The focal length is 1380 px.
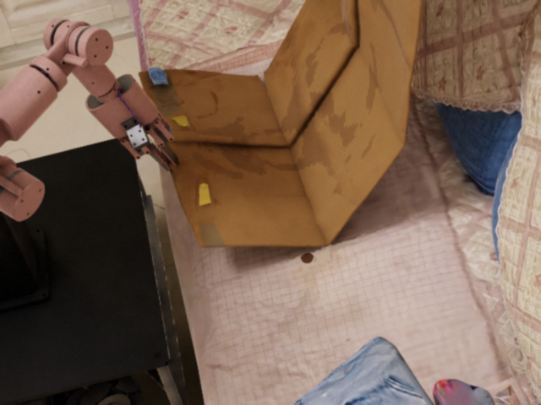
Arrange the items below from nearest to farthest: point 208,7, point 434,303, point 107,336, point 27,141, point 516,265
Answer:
1. point 516,265
2. point 434,303
3. point 107,336
4. point 208,7
5. point 27,141

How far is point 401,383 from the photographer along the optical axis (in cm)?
190.3

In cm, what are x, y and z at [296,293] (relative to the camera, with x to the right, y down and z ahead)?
(4.3, 15.1, 229.1)

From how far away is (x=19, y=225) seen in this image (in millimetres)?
2495

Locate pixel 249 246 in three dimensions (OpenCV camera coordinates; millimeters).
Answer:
(-36, 76, 2370)

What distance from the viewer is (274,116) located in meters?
2.53

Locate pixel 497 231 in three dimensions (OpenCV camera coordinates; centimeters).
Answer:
(35.1, 4.5, 213.6)

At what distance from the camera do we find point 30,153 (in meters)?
3.24

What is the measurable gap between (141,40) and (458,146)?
76.9cm

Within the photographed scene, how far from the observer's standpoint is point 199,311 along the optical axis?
7.637 feet

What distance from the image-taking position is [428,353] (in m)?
2.17

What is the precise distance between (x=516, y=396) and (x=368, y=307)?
0.29 metres

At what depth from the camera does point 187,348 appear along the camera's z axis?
2808 mm

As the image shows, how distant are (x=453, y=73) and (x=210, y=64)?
55.1 centimetres

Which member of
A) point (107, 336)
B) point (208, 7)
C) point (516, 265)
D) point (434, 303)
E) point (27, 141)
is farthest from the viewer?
point (27, 141)

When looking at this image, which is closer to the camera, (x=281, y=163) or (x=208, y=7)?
(x=281, y=163)

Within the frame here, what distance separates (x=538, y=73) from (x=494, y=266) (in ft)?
1.13

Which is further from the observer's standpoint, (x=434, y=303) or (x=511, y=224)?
(x=434, y=303)

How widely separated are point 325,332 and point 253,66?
64.3 cm

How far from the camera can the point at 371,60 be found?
7.468 feet

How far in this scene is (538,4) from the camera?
2102 millimetres

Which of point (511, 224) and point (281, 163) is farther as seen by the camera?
point (281, 163)

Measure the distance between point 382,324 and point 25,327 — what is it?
2.214 feet
